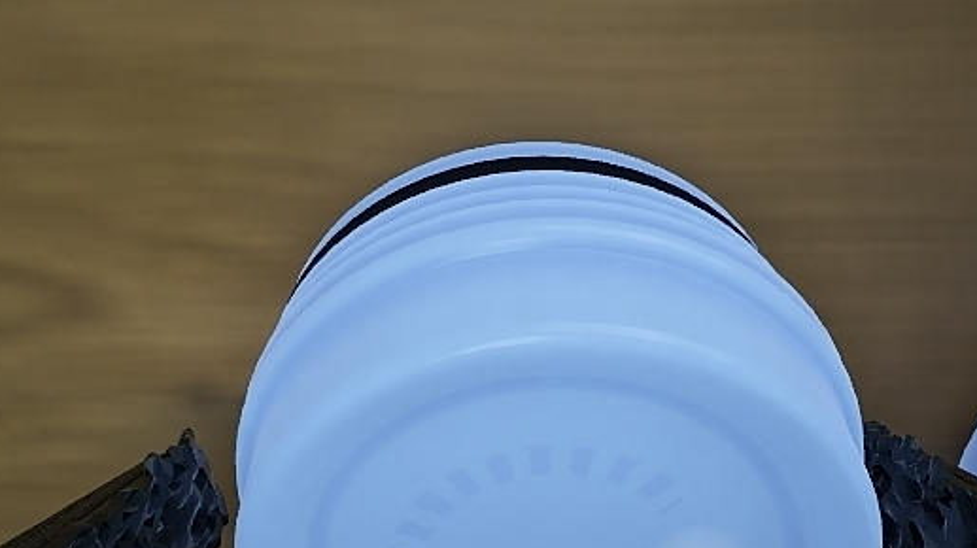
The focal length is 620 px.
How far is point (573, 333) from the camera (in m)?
0.056
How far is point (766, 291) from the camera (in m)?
0.068
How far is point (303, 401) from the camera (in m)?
0.062
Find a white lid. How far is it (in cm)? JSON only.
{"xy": [509, 397], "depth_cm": 6.3}
